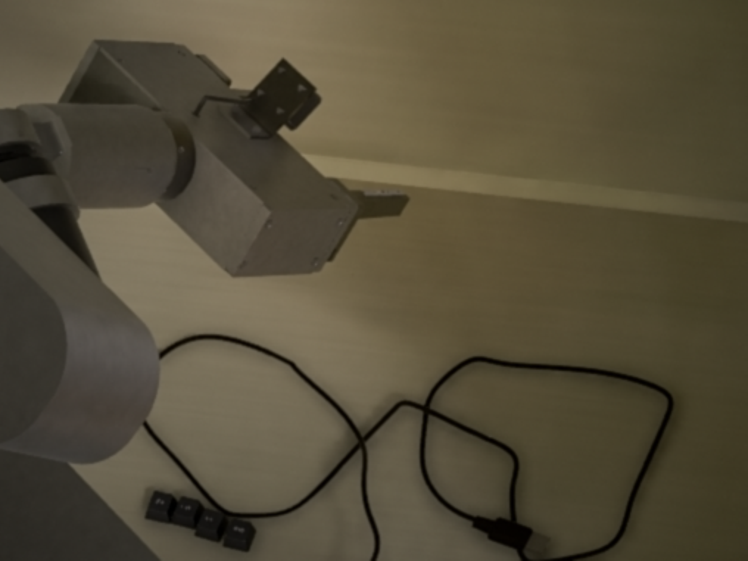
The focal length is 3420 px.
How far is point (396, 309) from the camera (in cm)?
232.8
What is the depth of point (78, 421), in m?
0.84
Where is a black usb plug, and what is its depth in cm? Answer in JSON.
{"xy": [516, 535], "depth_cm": 219.7}
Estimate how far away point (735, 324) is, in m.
2.30
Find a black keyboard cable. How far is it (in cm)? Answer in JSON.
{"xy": [339, 410], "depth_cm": 227.2}
